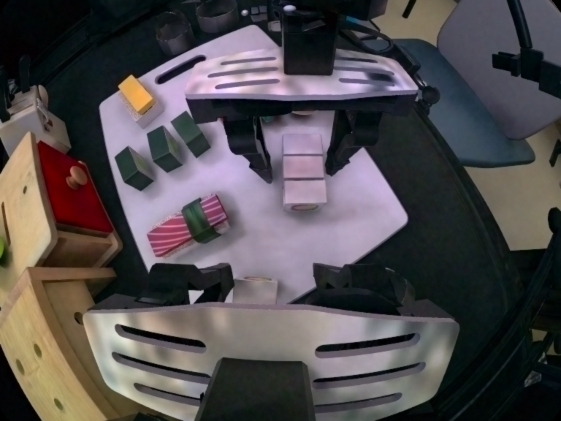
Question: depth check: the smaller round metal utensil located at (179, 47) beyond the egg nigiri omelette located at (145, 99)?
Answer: yep

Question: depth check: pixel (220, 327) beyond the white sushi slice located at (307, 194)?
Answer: nope

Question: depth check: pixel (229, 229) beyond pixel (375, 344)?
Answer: yep

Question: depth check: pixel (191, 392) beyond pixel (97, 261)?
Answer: nope

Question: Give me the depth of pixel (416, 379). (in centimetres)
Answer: 6.5 cm

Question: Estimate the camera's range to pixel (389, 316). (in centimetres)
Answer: 6.6 cm

